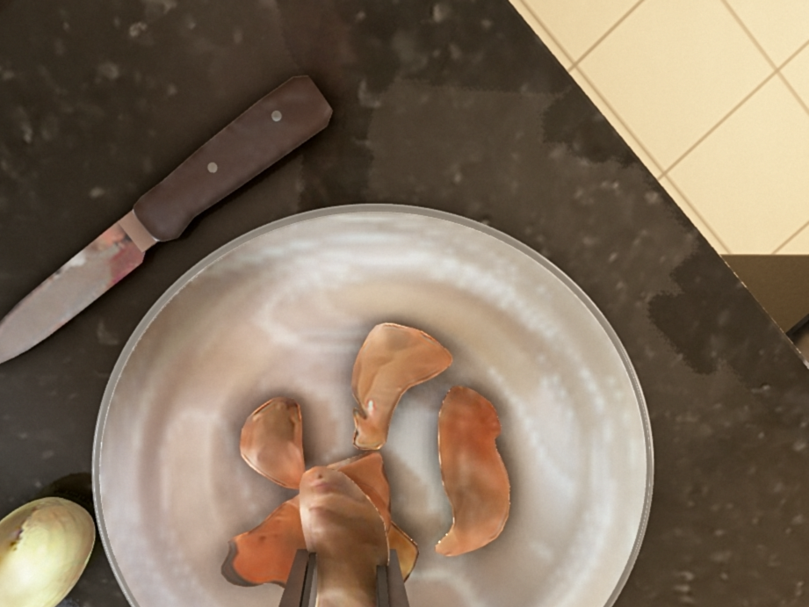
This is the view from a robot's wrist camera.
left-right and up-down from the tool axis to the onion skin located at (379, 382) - right: 1.3 cm / up: 5.7 cm
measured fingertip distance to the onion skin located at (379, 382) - 7.1 cm
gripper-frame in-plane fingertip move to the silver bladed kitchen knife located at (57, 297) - left: 12.3 cm / up: 9.0 cm
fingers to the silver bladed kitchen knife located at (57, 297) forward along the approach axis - 5.5 cm
